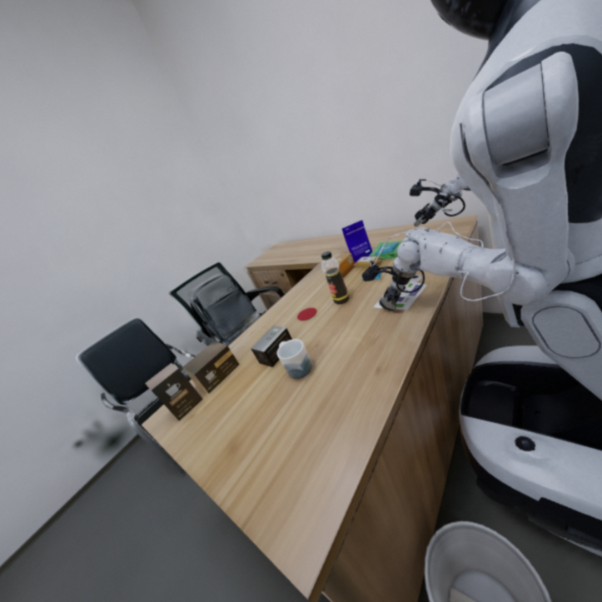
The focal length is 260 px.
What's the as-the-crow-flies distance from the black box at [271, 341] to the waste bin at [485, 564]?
975 mm

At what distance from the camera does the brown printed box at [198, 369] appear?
913 mm

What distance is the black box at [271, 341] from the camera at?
938 mm

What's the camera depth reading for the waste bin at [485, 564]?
830 mm

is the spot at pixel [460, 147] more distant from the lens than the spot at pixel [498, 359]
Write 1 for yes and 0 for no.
0

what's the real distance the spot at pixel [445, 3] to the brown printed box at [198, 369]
1103 mm

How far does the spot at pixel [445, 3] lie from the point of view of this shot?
492 mm

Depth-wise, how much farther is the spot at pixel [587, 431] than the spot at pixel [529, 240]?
347 mm

